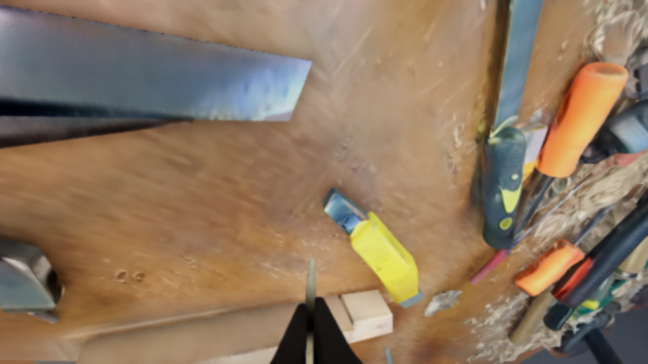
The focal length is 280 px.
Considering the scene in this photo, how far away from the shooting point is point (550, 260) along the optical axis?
327mm

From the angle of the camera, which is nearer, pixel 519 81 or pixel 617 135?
pixel 519 81

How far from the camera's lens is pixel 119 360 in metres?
0.185

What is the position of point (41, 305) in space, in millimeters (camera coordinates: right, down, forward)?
(-157, 69, 153)

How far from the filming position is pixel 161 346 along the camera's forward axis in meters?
0.197

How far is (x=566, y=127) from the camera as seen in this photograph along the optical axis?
20.0 cm

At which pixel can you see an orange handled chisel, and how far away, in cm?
(556, 160), 21.3 cm

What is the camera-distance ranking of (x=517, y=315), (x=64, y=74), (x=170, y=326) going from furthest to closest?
(x=517, y=315) → (x=170, y=326) → (x=64, y=74)

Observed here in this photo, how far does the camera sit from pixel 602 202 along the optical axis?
0.986 feet

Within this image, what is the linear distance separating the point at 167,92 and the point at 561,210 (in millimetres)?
366

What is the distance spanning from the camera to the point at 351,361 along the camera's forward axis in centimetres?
6.3

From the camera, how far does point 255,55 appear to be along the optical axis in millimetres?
127

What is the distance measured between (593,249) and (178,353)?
1.399 feet

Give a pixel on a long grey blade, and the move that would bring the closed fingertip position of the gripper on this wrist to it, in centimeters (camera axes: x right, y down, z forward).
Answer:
(126, 74), offset (-7.8, -9.5, 1.2)

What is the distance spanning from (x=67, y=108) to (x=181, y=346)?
6.71 inches

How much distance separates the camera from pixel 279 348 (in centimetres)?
7.3

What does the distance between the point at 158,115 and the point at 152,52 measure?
2.7cm

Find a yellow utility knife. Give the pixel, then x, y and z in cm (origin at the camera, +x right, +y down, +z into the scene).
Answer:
[380, 248], at (4.4, 5.2, 21.6)

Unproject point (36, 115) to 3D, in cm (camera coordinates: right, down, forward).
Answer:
(-11.8, -2.7, 11.3)

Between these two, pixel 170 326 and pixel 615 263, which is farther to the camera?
pixel 615 263
